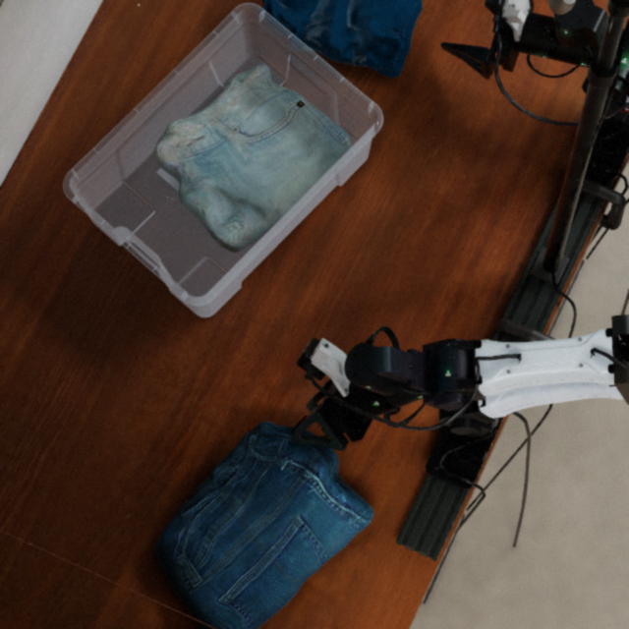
Prompt: Camera distance of the surface at (364, 309)? Use a full sentence.
Response: Relative to the camera, the surface at (364, 309) sits at a depth of 3.33 metres.

Prompt: How far off is the dark blue folded jeans at (282, 487) from the surface at (152, 74)? Use a full sentence.
Response: The real-world distance between the surface at (152, 74) and the dark blue folded jeans at (282, 487) is approximately 0.67 metres.

Prompt: In this image, is the dark blue folded jeans at (282, 487) over 5 metres away from the camera? Answer yes or no.
Response: No

Prompt: how far away is the surface at (83, 98) from the camera in this shot
Use a full sentence.
Response: The surface at (83, 98) sits 3.44 metres from the camera.

Prompt: Compared with the surface at (433, 16), is the surface at (618, 10) farther from the camera? Answer yes or no.
Response: No

Prompt: Determine the distance from the surface at (433, 16) to the surface at (364, 309). Use a full sentence.
Response: The direct distance between the surface at (433, 16) and the surface at (364, 309) works out to 0.46 metres.

